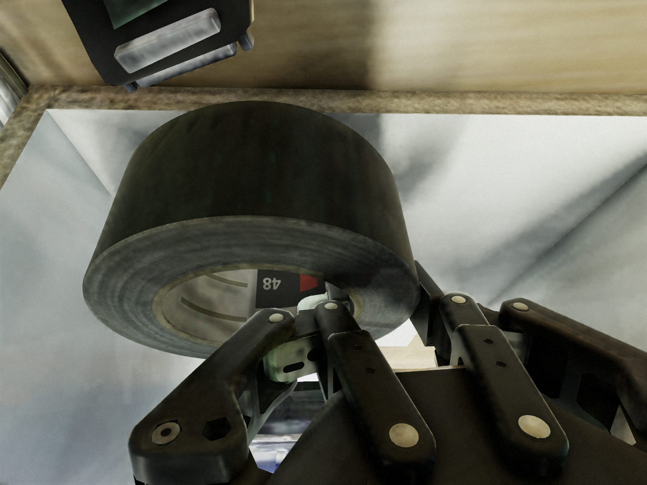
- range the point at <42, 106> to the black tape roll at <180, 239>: 11.0 centimetres
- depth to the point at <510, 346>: 9.3 centimetres
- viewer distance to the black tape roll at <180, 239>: 10.2 centimetres
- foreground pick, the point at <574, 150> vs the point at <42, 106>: The point at <42, 106>
